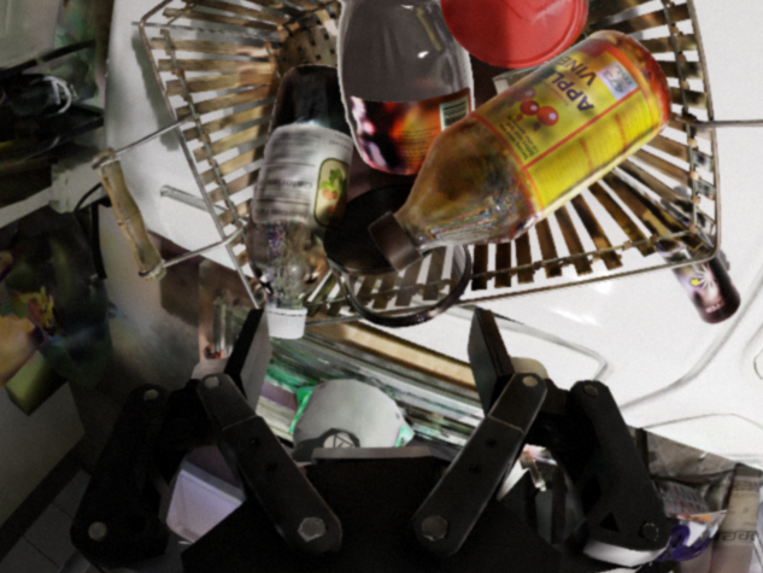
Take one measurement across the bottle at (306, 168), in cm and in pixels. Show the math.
Real size: about 16.9 cm
Endpoints: (274, 307), (331, 66)
Size in pixels = sqrt((331 - 274)^2 + (307 - 66)^2) = 248 px
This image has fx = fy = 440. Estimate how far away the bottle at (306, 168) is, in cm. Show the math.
Distance = focal length * real size / size in pixels = 440 * 16.9 / 248 = 30.0 cm
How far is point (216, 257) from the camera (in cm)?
53.3
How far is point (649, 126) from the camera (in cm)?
18.9
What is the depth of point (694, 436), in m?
0.431
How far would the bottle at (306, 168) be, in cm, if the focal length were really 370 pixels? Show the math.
Distance = focal length * real size / size in pixels = 370 * 16.9 / 248 = 25.2 cm
